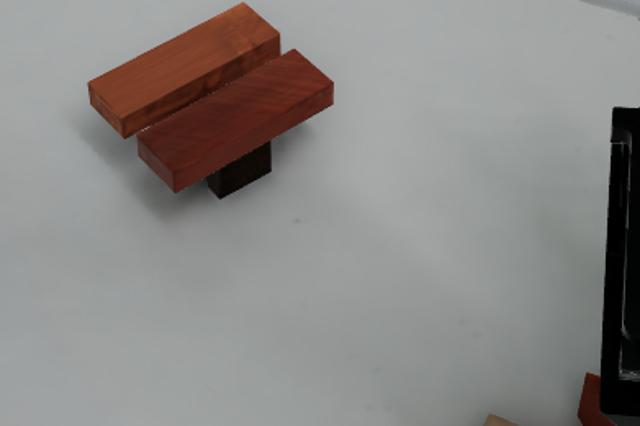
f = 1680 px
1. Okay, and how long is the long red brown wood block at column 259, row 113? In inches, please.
3.6
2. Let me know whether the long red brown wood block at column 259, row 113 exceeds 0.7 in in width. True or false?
true
